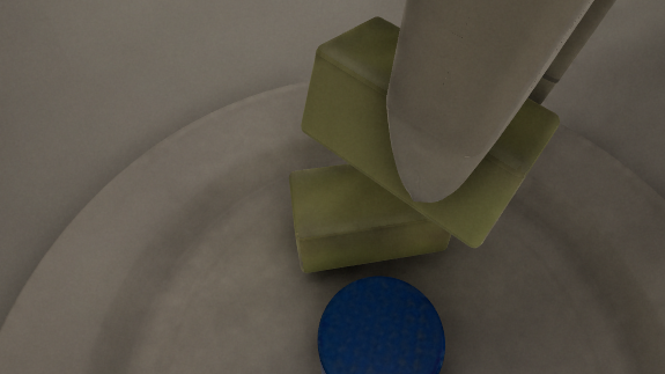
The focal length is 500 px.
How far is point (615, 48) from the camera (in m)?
0.196
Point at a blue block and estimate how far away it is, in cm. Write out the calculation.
Location: (376, 322)
Edge pixels: (319, 353), (444, 353)
Apparent span = 444 − 319 = 125 px
Physical span ≈ 2.5 cm
Distance = focal length × physical span ÷ apparent span = 500 × 2.5 ÷ 125 = 10.0 cm
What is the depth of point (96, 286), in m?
0.121
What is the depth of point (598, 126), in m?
0.169
